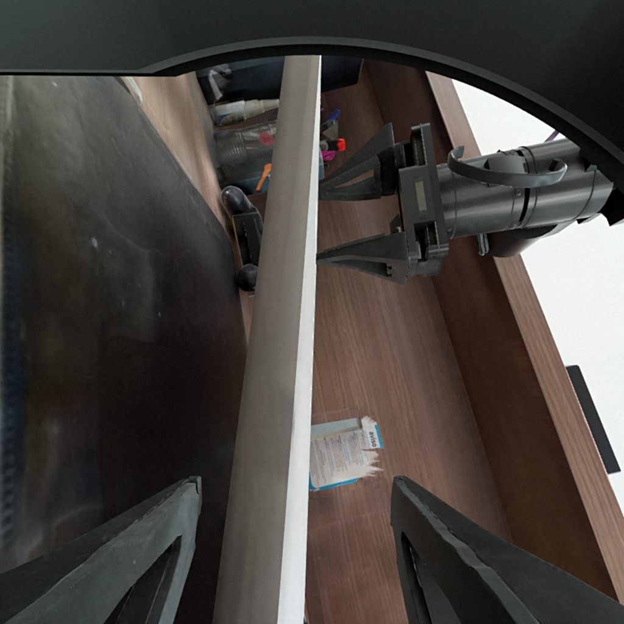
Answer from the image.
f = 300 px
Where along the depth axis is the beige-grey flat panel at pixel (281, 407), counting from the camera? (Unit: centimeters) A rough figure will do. Estimated at 9 centimeters.
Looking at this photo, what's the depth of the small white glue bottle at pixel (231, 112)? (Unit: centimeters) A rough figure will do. It's 48 centimeters away.
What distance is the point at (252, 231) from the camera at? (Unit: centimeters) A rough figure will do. About 41 centimeters from the camera.
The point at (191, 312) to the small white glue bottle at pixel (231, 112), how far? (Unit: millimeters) Around 402 millimeters.
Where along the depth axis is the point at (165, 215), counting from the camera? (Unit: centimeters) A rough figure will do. Close to 22 centimeters.
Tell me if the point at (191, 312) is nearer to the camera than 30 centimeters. Yes.
